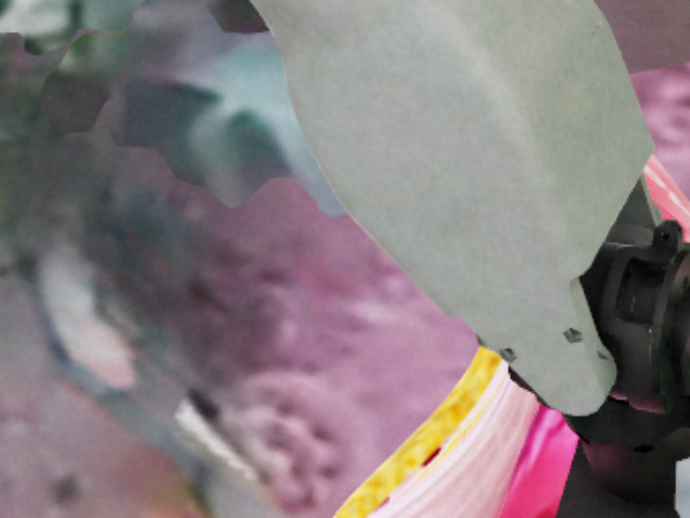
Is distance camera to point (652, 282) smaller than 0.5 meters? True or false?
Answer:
false
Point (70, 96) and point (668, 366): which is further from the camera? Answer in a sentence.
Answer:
Of the two, point (70, 96) and point (668, 366), the farther is point (70, 96).
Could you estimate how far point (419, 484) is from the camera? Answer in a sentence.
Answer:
Point (419, 484) lies at roughly 1.001 meters from the camera.
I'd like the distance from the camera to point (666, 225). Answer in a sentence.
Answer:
Point (666, 225) is at a depth of 0.896 meters.
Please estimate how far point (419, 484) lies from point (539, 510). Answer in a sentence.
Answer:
The actual distance between point (419, 484) and point (539, 510) is close to 0.176 meters.
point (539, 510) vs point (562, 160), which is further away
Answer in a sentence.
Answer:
For point (539, 510) versus point (562, 160), the deeper object is point (539, 510).
